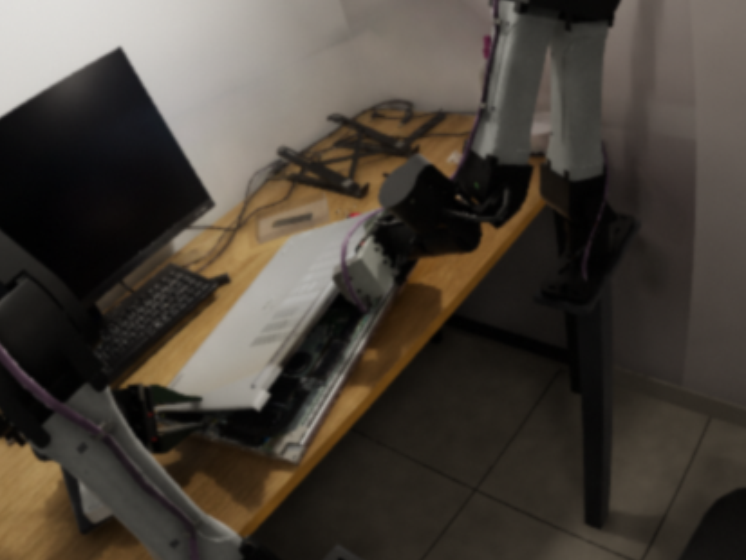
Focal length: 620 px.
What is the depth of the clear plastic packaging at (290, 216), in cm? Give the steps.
Physical span ≈ 14.3 cm
Endpoints: (254, 229), (326, 205)
Span in pixels = √((326 - 254)² + (229 - 205)²) = 76 px
Depth = focal length × physical span / span in pixels = 620 × 14.3 / 76 = 116.7 cm
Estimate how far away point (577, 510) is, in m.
1.318
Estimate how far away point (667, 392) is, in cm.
143.9
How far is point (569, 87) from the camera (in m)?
0.660
